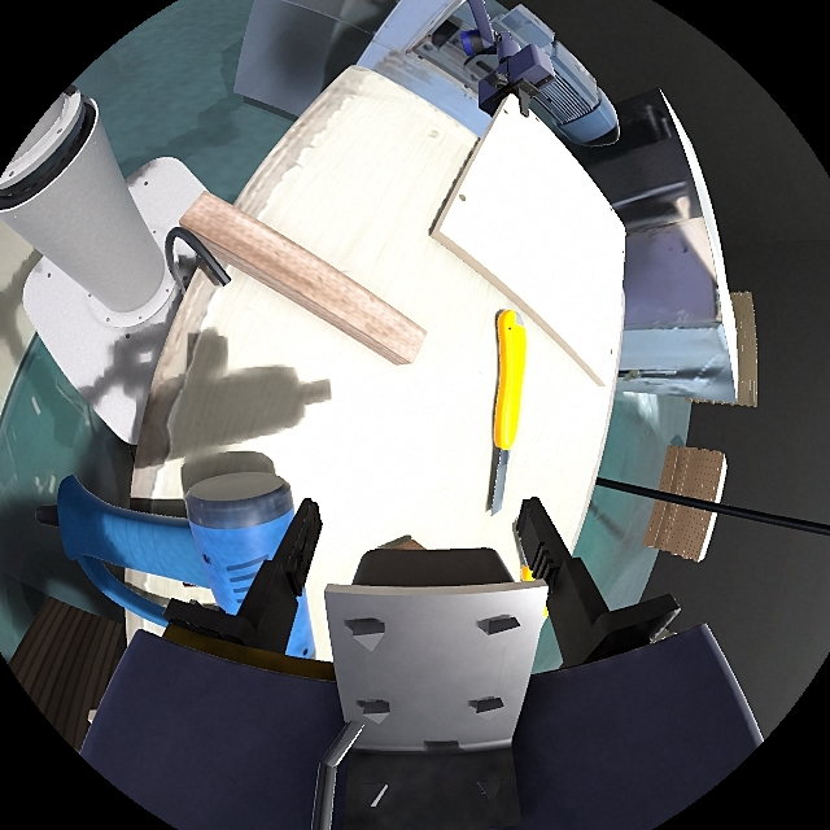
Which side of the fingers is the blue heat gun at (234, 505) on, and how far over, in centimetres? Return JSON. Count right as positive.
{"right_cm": -10.5}
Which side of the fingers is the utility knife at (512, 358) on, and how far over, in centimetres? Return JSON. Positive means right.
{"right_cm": 10.0}
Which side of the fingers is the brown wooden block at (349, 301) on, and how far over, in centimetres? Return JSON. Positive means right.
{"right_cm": -5.0}
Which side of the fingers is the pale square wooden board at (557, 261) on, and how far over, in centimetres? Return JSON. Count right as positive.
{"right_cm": 18.1}
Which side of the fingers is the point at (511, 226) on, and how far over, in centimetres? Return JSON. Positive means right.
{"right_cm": 10.7}
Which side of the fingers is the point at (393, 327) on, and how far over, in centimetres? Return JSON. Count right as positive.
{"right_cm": -1.9}
